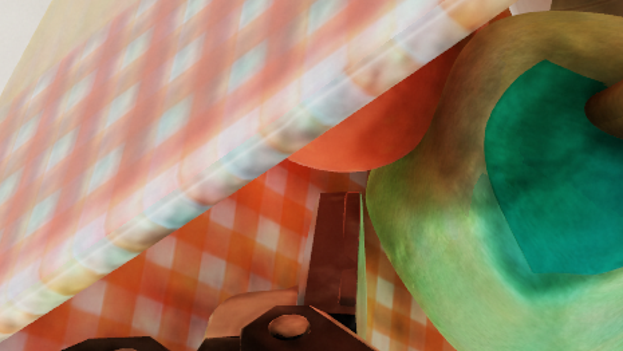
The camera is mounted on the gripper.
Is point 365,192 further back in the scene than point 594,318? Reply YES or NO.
YES.
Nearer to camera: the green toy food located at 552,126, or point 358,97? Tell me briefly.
It's point 358,97.
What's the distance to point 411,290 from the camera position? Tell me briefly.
Point 411,290 sits about 0.189 metres away.
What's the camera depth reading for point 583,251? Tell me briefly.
0.151 metres.
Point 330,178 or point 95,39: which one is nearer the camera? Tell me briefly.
Point 95,39 sits closer.
